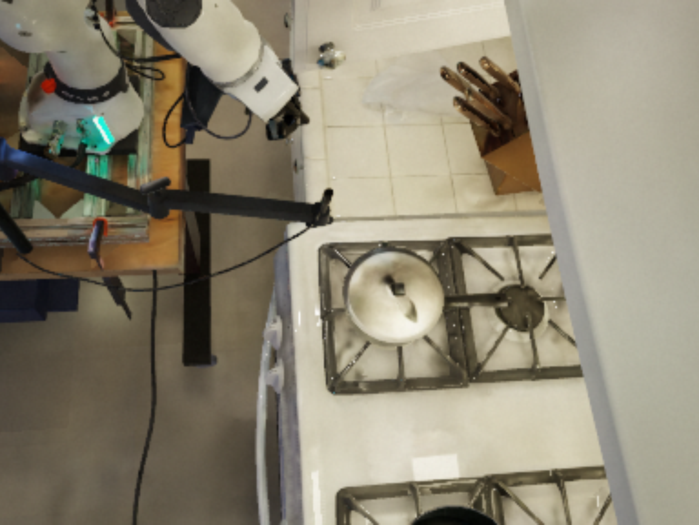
As far as I can tell, the oven door at (268, 350) is 4.3 feet from the camera.
Of the spot at (521, 327) and the knife at (485, 64), the more distant from the viewpoint is the spot at (521, 327).
The depth of the burner cap at (525, 301) is 4.0 feet.
Between the spot at (286, 8) and the burner grate at (330, 347), the one that comes first in depth is the burner grate at (330, 347).
Ranking the spot at (283, 312) and the spot at (270, 489) by depth, the farther comes out as the spot at (270, 489).
The distance from the camera to the spot at (448, 99) exceeds that to the spot at (506, 514) by 0.9 feet.
From the viewpoint of this photo, the spot at (415, 192) is 4.2 feet away.
From the burner cap at (525, 301) to the oven door at (268, 350) it is 1.5 feet.
